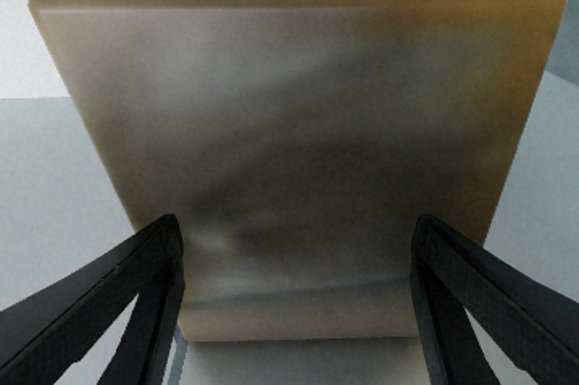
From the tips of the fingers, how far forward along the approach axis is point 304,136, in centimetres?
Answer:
Approximately 1.1 centimetres.
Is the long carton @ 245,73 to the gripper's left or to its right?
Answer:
From what I can see, left.
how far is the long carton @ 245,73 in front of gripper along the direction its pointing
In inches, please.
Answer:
Still 0.4 inches.
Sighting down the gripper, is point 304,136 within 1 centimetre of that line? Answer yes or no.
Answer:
no
